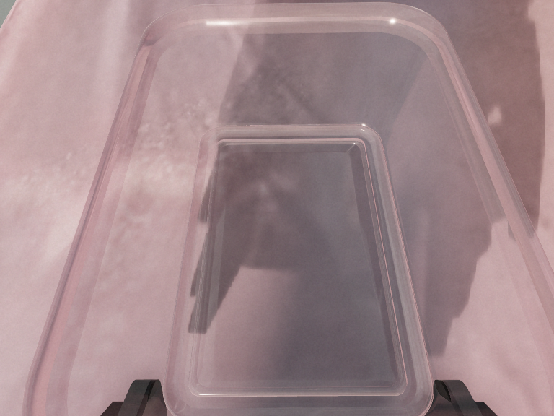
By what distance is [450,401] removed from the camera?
0.091 m

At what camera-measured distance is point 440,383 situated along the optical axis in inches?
3.79

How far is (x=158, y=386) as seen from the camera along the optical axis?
9.9 cm

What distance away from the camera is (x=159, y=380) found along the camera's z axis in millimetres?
100

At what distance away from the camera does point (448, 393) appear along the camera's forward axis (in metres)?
0.093
